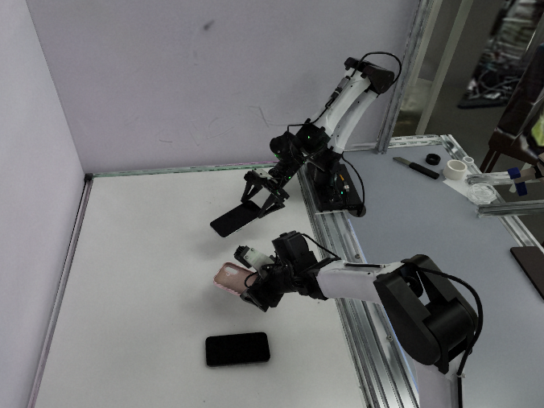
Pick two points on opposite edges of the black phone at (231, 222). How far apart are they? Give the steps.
Actual size ≈ 14.7 cm
Edges: (215, 232), (258, 206)
Apparent size = sqrt((258 - 215)^2 + (232 - 206)^2) = 50 px
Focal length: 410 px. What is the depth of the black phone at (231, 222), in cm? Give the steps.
Depth = focal length * actual size / apparent size = 410 * 14.7 / 50 = 120.5 cm
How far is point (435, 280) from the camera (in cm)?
58.5
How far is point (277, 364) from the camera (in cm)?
94.2
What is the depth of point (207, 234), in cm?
123.4
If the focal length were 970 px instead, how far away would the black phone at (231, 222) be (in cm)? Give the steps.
Depth = focal length * actual size / apparent size = 970 * 14.7 / 50 = 285.2 cm
